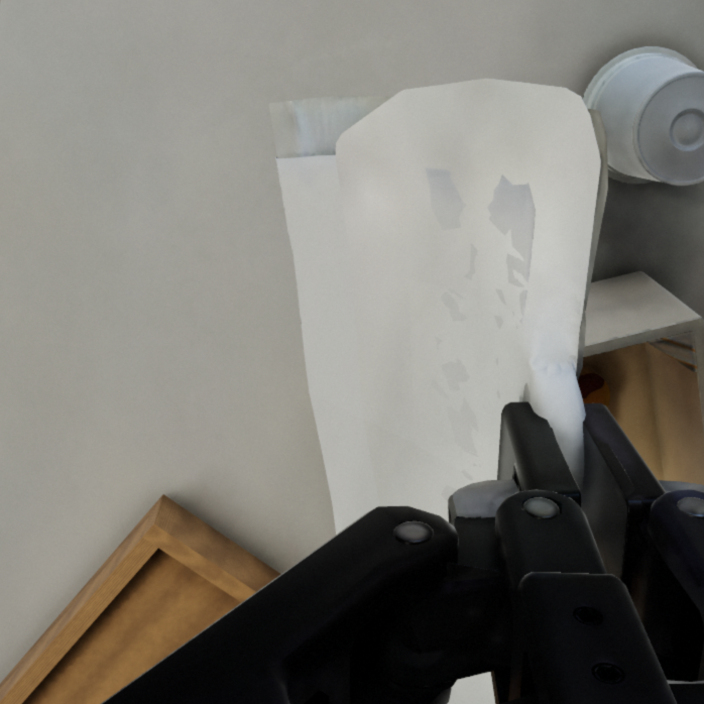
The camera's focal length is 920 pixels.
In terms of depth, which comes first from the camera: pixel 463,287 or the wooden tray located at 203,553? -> pixel 463,287
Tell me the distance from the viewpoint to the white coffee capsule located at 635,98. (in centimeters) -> 30.7
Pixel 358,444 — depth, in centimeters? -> 24.3
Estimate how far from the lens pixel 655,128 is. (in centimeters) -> 30.3
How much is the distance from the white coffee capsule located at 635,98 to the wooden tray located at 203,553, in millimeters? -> 242
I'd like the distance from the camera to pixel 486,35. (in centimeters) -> 33.8
